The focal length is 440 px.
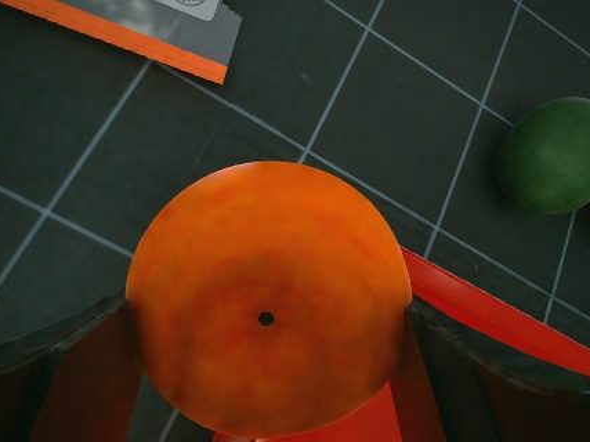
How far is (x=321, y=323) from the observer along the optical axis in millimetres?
117

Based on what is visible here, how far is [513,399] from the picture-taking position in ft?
0.237

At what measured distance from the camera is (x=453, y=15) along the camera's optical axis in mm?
348

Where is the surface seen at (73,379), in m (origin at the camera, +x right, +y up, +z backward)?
(-0.045, -0.032, -0.088)

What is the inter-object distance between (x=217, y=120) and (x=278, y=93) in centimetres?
4.6

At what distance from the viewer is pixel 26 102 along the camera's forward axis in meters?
0.235

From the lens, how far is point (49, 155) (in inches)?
9.19

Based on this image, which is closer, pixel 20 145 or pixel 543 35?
pixel 20 145

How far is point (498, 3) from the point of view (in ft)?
1.200

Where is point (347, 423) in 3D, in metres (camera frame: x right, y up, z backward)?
(0.030, -0.116, -0.253)

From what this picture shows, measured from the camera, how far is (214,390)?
0.398 feet

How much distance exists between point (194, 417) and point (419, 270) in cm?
11.9

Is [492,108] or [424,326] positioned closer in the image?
[424,326]

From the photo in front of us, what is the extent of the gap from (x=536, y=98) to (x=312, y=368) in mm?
335

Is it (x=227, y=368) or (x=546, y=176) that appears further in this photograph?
(x=546, y=176)

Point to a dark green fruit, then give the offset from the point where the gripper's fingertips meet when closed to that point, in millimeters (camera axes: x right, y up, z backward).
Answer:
[571,133], offset (178, 73, -134)

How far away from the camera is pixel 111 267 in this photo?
0.233m

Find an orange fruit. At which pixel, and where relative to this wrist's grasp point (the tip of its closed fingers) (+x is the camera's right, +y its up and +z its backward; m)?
(265, 278), offset (0.001, 0.004, 0.028)

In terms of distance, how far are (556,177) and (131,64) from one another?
10.51 inches
